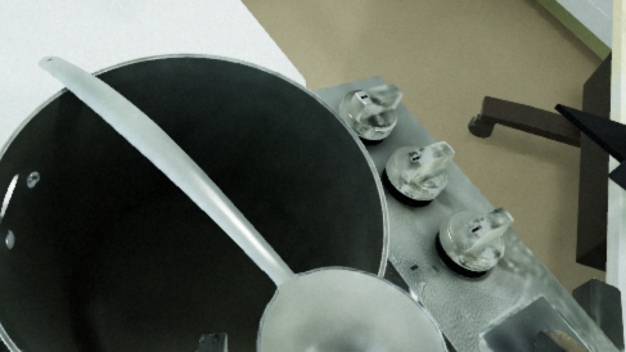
> Between the range knob @ <365, 107> and the steel ladle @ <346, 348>, which sits closer to the tool tip? Return JSON.
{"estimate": "steel ladle"}
> how much further does the gripper need to advance to be level with the point at <409, 271>
Give it in centimetres. Return JSON.
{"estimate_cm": 23.7}
> Would you need to slide right to line up with the point at <409, 271>? Return JSON.
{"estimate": true}
> my fingertips and the point at <372, 310>: how far apart in centimetres? Return JSON.
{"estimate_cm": 5.2}
